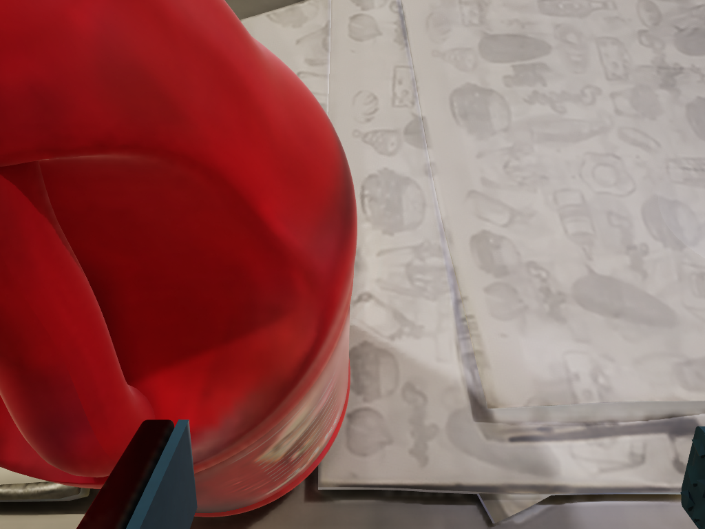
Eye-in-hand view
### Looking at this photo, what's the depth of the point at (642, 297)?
Depth: 36.2 centimetres.

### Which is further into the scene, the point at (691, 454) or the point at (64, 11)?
The point at (691, 454), it's more distant.

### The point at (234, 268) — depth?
Somewhere near 14.7 centimetres.

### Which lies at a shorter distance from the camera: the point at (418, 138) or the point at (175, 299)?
The closer one is the point at (175, 299).

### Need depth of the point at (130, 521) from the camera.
About 9.1 centimetres.

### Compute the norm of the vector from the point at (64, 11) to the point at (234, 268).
They're about 7.0 centimetres apart.

